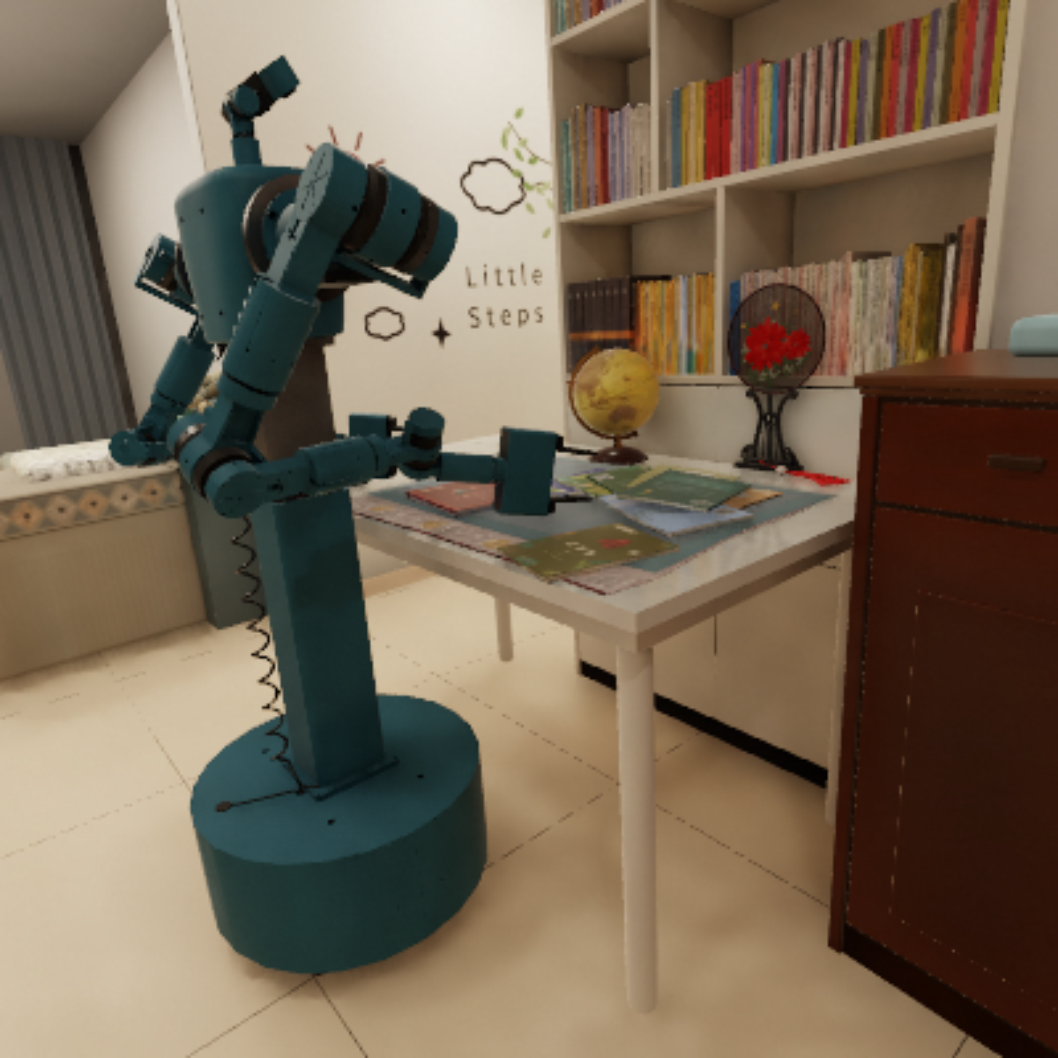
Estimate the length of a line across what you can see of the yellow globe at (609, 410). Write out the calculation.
Real span ≈ 27.4 cm
Endpoints: (601, 462), (620, 349)
Span in the image = √((620 − 601)² + (462 − 349)²) = 115 px
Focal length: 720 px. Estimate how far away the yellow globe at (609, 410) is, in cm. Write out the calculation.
Distance from the camera = focal length × real span / span in the image = 720 × 27.4 / 115 = 171.5 cm
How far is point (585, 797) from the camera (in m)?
1.73
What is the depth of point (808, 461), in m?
1.54
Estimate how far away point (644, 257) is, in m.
2.10
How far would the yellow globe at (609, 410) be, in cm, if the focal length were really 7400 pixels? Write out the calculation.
Distance from the camera = focal length × real span / span in the image = 7400 × 27.4 / 115 = 1763.1 cm
